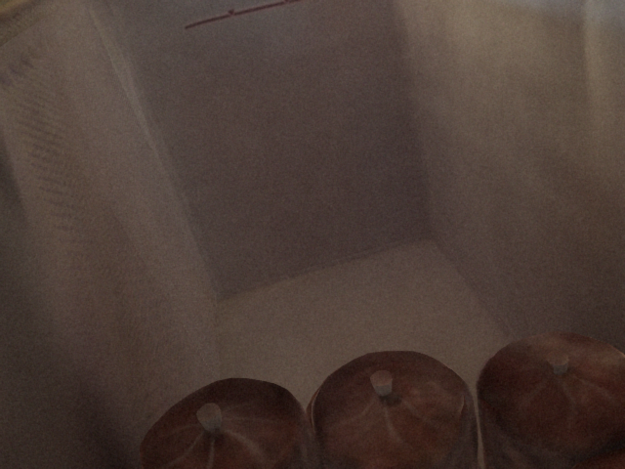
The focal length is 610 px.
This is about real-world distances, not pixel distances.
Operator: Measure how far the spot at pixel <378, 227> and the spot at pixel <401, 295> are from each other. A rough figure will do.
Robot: 18 centimeters
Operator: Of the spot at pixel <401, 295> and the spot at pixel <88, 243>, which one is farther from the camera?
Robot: The spot at pixel <401, 295>
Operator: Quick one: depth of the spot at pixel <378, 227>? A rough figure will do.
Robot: 122 centimeters
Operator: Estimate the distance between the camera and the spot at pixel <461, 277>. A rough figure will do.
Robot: 109 centimeters
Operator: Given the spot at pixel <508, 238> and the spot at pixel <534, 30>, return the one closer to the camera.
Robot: The spot at pixel <534, 30>
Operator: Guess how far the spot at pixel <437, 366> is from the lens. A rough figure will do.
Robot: 49 centimeters
